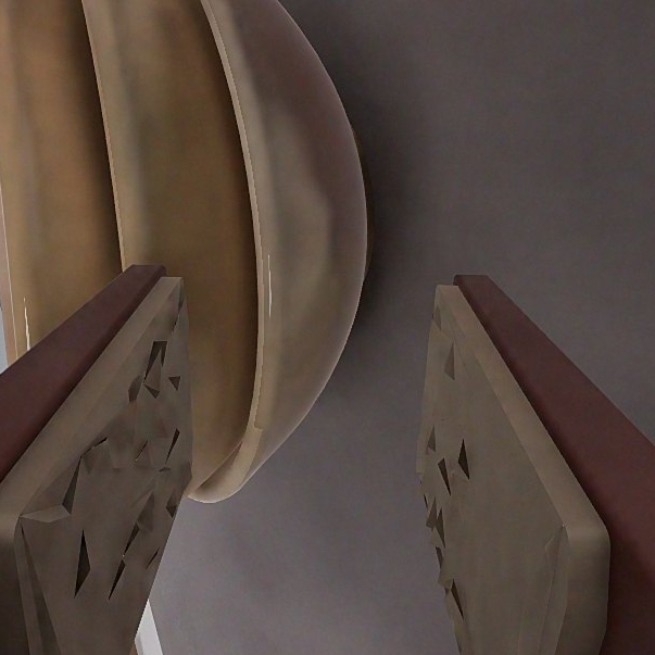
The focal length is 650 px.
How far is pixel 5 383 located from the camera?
41 millimetres

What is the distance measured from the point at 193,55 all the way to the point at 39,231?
37 mm

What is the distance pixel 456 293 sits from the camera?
0.063 meters

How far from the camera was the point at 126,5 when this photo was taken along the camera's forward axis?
0.091 meters

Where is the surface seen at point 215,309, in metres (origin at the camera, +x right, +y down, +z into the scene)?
(-0.017, -0.003, 0.099)

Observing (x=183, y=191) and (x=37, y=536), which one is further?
(x=183, y=191)

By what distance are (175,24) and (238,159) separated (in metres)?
0.022

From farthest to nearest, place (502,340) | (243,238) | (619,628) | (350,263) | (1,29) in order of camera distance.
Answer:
(350,263) > (243,238) > (1,29) > (502,340) > (619,628)

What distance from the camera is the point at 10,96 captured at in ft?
0.265

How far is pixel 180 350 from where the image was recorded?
6.3 cm

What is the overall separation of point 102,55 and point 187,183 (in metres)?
0.019

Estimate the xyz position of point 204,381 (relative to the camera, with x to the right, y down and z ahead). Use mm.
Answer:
(-19, 9, 102)

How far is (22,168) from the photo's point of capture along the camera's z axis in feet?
0.264

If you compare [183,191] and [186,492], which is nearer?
[183,191]

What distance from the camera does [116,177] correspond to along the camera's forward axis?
86mm

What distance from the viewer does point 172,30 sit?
0.097m

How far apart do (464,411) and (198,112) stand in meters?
0.067

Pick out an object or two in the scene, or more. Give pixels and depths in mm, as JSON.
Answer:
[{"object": "brown bowl", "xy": [302, 324], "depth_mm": 110}]
